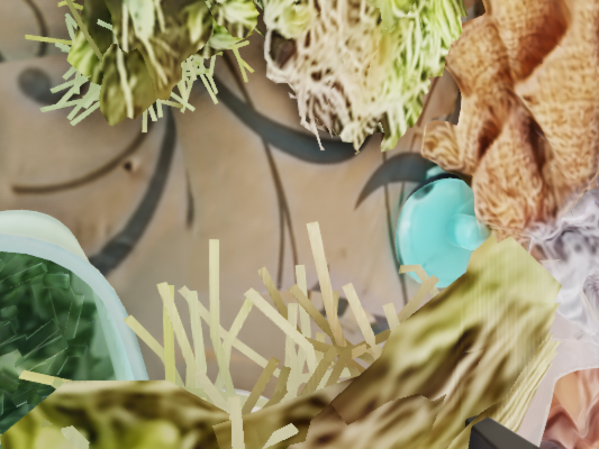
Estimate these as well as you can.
**Question:** Let me know the depth of the mint green plastic container at x=52, y=239. Tell me briefly.
**Answer:** Close to 0.160 meters.

**Question:** I want to know how far point x=332, y=70 is from the camera. Tell me briefly.
**Answer:** Looks like 0.251 meters.

**Question:** Need the closer of point x=465, y=86 and point x=193, y=307 to the camera. Answer in a sentence.
**Answer:** Point x=193, y=307 sits closer.

**Question:** what depth is point x=363, y=99 at
Answer in a sentence.
**Answer:** That's 0.263 meters.

**Question:** what depth is point x=296, y=0 at
Tell me briefly.
**Answer:** About 0.242 meters from the camera.

**Question:** quick check: point x=9, y=244 or point x=184, y=414 closer to cam? Answer in a sentence.
**Answer:** It's point x=184, y=414.

**Question:** How far is the mint green plastic container at x=52, y=239 from point x=193, y=307? Tell me briefly.
**Answer:** Straight line: 0.083 meters.

